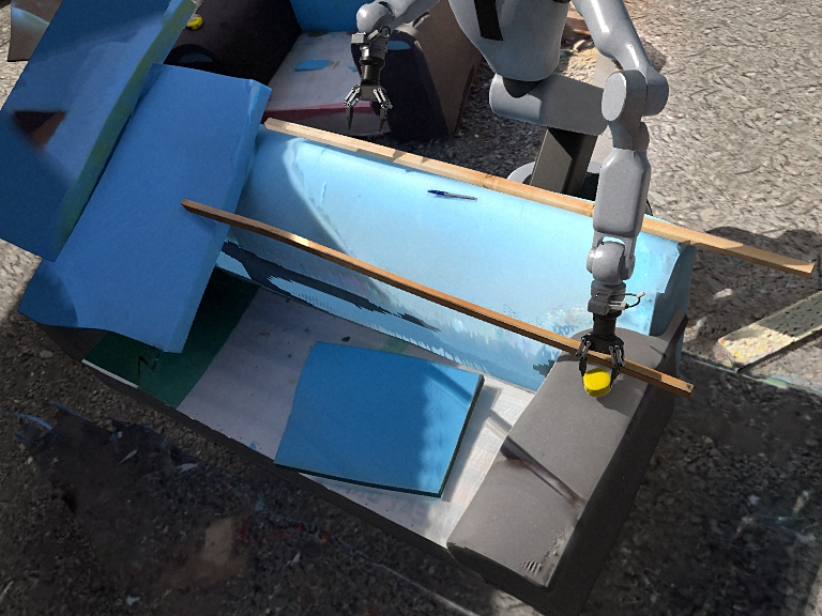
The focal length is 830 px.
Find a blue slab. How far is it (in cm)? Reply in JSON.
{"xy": [414, 416], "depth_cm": 241.3}
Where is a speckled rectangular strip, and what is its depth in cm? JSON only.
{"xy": [773, 330], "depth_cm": 254.3}
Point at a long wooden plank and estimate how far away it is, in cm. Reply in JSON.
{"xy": [539, 194], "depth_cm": 210.5}
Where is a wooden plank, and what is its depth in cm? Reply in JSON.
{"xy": [339, 258], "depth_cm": 229.8}
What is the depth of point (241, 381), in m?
2.776
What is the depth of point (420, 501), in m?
2.311
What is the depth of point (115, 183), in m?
2.821
